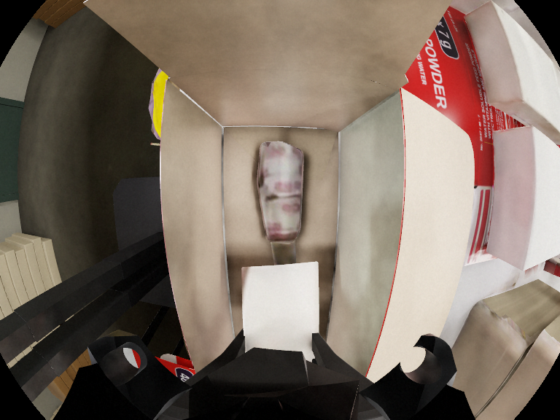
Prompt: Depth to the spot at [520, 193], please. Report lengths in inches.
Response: 4.2

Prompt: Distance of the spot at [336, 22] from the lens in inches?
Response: 1.5

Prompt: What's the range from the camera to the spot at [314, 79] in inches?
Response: 2.9

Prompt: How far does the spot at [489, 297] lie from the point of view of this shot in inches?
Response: 7.3

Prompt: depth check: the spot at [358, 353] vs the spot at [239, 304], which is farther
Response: spot at [239, 304]

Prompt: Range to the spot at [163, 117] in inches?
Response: 2.7

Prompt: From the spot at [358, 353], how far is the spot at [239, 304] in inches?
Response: 4.4

